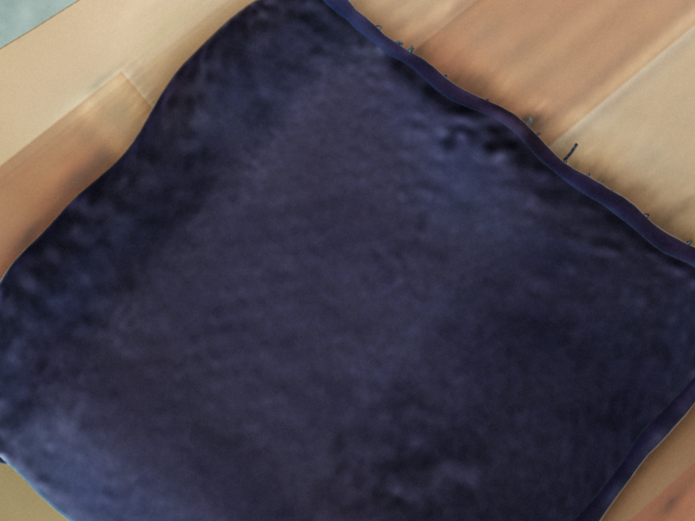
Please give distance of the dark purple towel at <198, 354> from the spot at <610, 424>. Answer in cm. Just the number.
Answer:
7.1
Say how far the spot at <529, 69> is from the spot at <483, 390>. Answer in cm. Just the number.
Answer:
6.2
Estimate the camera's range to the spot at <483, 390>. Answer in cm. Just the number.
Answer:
16.3
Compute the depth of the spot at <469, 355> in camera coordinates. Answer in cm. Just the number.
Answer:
16.4
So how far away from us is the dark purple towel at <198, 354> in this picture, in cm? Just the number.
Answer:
16.3
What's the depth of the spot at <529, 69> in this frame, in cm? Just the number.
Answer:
18.0
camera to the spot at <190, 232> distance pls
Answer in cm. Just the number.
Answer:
16.7
